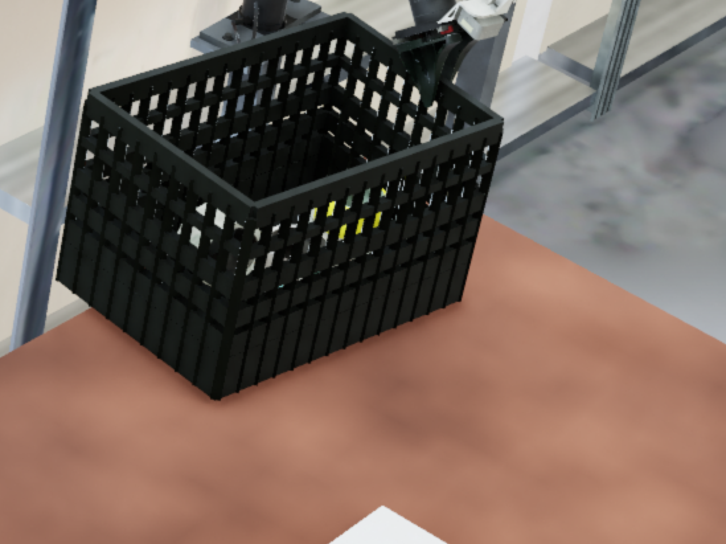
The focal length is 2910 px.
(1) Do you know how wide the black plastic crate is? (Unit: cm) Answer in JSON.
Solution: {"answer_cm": 40}
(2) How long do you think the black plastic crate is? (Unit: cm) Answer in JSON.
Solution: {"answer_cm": 57}
